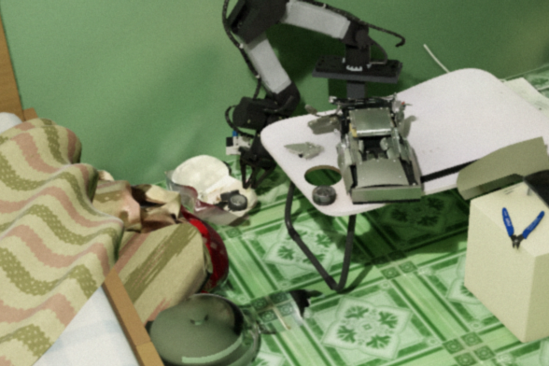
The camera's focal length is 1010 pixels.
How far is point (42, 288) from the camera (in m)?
1.75
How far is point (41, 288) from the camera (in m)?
1.75
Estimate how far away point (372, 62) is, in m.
2.46
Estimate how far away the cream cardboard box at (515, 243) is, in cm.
210.0
